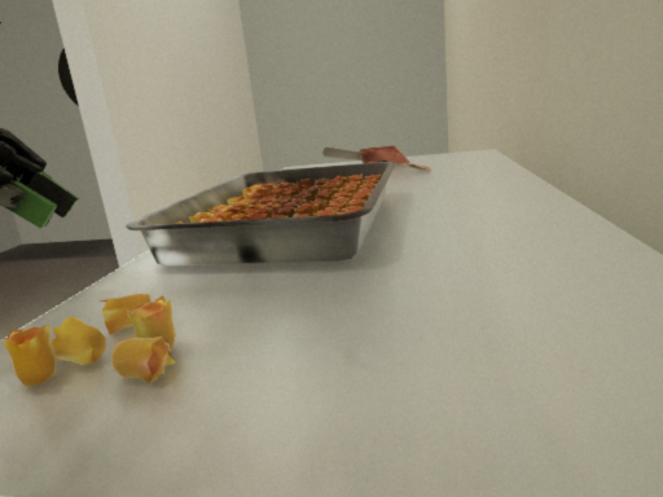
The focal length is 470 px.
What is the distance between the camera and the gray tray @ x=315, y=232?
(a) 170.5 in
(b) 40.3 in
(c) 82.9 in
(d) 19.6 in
d
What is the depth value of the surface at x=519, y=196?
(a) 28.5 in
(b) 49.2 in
a
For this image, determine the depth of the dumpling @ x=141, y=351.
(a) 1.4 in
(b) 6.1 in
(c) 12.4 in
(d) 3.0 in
c
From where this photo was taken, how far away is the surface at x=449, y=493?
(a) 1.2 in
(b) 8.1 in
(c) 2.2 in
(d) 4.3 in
b
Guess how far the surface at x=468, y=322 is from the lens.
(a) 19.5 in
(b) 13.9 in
b
